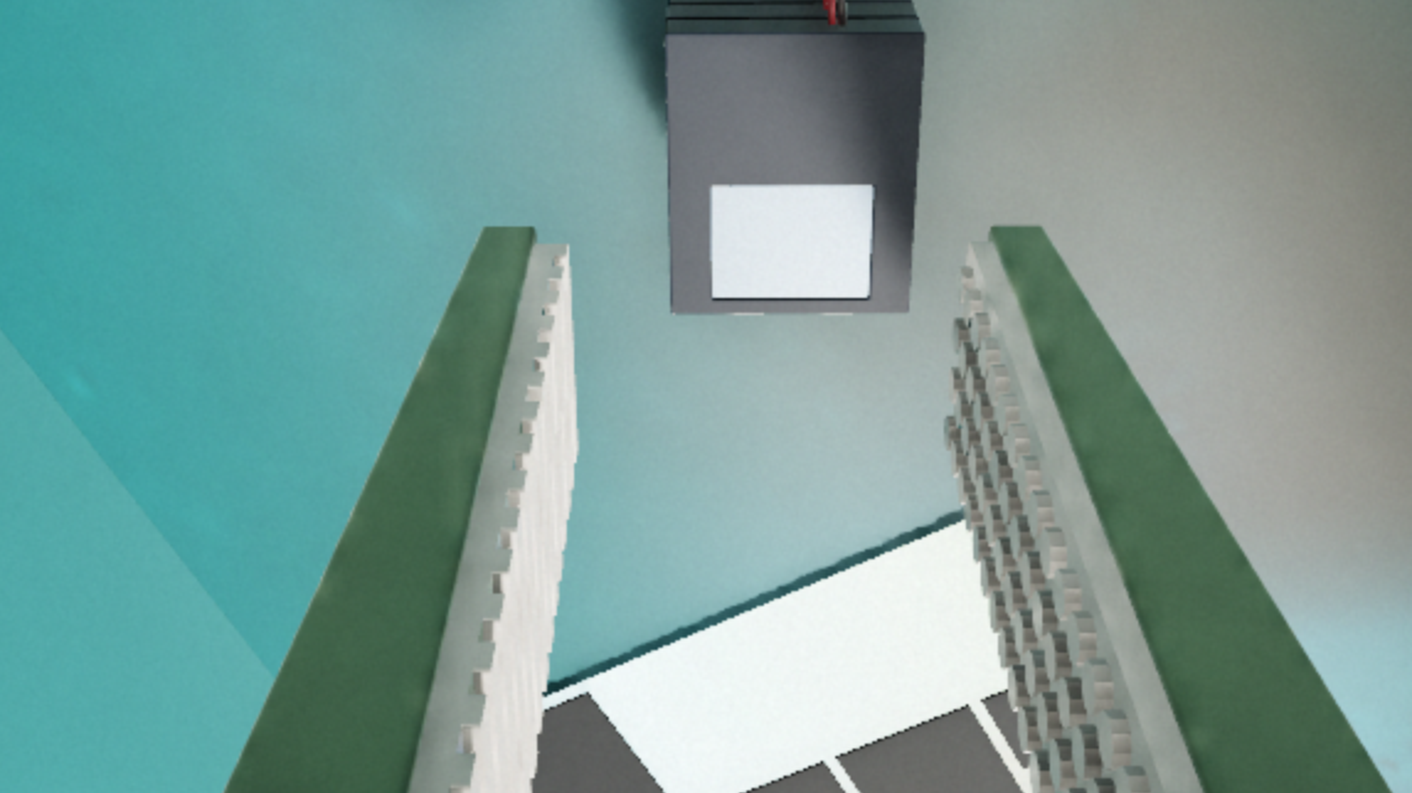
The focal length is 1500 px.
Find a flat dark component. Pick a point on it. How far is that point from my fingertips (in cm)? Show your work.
Where the fingertips would meet: at (761, 353), depth: about 13.5 cm
Flat dark component: at (765, 121), depth: about 14.5 cm
Ahead = object depth - fingertip depth = 14.5 - 13.5 = 1.0 cm
Right of the fingertips: about 0.1 cm
Down from the fingertips: about -2.2 cm
Straight-line distance = sqrt(ahead^2 + right^2 + down^2) = sqrt(1.0^2 + 0.1^2 + (-2.2)^2) = 2.4 cm
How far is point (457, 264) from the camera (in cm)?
19.6
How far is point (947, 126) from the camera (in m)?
0.187
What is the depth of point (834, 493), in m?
0.212
